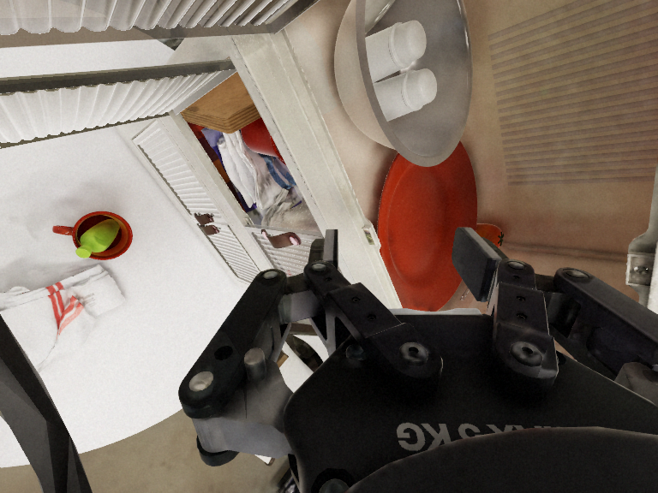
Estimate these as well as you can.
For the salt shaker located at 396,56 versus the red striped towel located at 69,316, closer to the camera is the salt shaker.
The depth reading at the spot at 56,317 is 570mm.
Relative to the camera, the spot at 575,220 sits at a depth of 437mm.
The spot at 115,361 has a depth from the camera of 673mm.
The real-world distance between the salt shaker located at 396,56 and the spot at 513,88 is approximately 201mm.
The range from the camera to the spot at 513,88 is 384mm.
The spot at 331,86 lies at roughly 309mm from the camera.
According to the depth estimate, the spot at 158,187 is 690mm from the camera.
